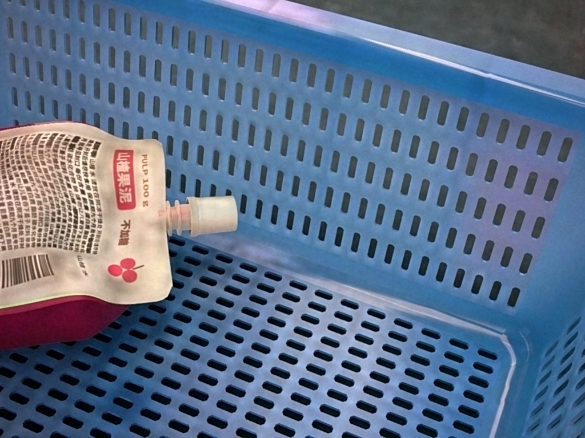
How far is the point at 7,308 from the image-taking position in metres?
0.295

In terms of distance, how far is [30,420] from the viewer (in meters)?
0.297

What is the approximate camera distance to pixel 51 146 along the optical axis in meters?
0.330

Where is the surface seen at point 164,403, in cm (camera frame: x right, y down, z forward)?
(-4.9, 7.1, 30.8)

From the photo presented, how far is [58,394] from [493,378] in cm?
16.9

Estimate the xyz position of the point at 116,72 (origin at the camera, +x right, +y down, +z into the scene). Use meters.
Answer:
(-0.077, -0.064, 0.351)

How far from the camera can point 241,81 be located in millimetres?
328

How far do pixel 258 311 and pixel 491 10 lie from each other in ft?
0.985

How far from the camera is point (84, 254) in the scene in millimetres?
317

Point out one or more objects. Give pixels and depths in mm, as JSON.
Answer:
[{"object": "blue basket", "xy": [555, 271], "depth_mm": 311}]

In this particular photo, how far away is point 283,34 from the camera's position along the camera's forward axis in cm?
31.0

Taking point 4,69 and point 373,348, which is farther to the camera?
point 4,69

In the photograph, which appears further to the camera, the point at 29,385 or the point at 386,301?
the point at 386,301

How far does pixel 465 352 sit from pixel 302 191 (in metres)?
0.094

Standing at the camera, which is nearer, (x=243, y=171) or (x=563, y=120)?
(x=563, y=120)

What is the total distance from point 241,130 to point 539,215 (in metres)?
0.125

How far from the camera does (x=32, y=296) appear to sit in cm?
29.6

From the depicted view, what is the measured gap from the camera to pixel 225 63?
0.327 m
